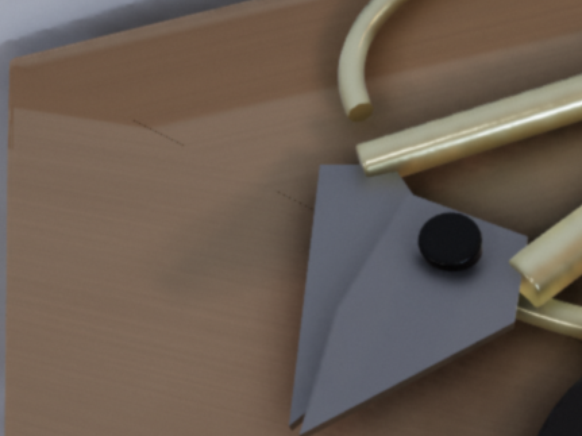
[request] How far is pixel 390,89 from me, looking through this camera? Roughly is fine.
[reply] Around 18 cm.
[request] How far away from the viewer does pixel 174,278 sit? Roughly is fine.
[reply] Around 16 cm.
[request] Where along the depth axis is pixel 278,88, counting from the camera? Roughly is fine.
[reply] Around 18 cm.
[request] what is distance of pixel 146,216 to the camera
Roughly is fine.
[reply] Around 17 cm.
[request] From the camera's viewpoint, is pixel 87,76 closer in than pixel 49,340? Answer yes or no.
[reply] No.
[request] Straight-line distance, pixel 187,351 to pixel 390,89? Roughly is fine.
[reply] Around 6 cm.
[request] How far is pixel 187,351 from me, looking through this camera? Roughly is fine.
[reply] Around 16 cm.
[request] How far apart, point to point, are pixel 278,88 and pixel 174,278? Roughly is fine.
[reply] Around 5 cm.
